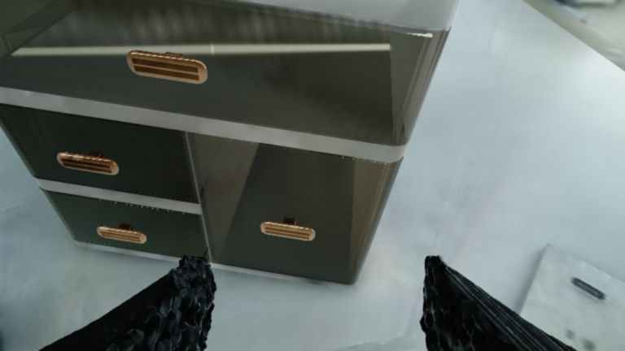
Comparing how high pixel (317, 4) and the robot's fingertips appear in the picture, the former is higher.
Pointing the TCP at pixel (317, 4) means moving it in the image up.
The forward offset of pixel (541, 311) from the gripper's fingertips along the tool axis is 12.2 centimetres.
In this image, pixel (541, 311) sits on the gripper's right.
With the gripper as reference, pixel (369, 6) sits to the right.
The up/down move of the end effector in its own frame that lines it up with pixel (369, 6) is 6.0 centimetres up.
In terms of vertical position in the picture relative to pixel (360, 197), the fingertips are further down.
